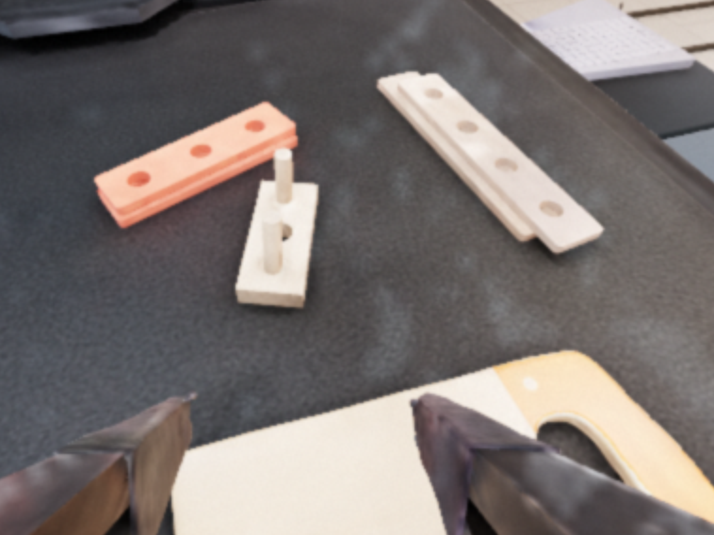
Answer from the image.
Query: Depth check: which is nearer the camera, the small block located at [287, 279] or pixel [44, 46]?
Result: small block located at [287, 279]
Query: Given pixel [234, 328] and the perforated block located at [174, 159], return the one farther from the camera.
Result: perforated block located at [174, 159]
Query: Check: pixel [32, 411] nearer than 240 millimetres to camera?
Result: yes
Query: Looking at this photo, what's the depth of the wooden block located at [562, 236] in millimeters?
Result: 222
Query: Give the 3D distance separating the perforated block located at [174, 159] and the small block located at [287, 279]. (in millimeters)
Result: 100
